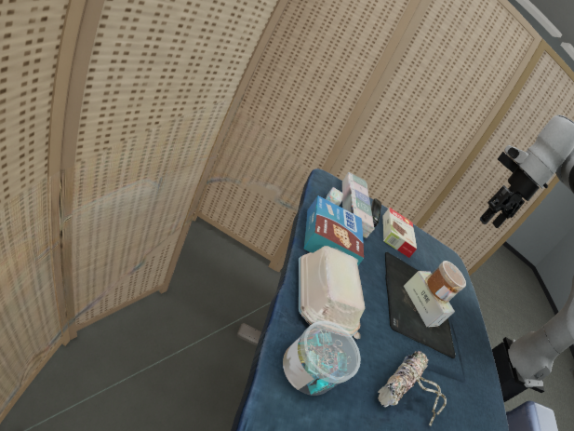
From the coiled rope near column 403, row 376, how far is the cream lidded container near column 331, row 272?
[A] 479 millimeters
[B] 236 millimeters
[B]
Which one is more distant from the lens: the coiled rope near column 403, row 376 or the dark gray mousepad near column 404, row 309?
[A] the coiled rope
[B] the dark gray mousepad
[B]
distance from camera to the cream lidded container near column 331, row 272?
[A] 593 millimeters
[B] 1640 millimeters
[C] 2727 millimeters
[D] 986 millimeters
[A]
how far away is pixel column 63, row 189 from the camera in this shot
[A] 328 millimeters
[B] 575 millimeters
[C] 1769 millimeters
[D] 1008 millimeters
[B]
